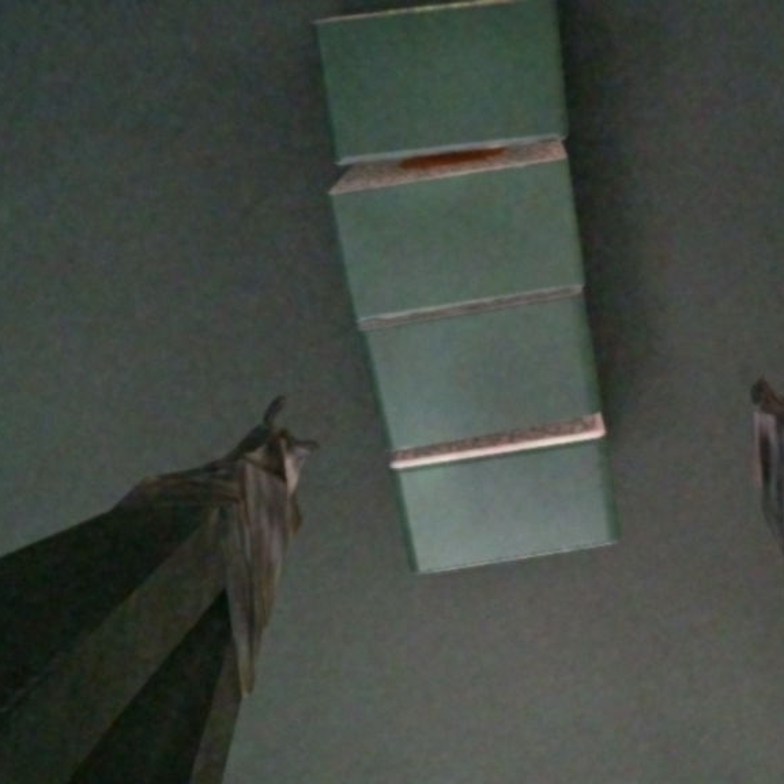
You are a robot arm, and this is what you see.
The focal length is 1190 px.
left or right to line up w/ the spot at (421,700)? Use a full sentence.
In the photo, the spot at (421,700) is found to the left of the gripper.
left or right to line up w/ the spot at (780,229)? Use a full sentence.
In the photo, the spot at (780,229) is found to the right of the gripper.
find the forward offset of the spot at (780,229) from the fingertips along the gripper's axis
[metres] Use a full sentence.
Depth-wise, along the approach, the spot at (780,229) lies in front of the fingers by 0.078 m.
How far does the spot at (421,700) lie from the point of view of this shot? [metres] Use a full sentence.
By my estimate, the spot at (421,700) is 0.255 m from the camera.
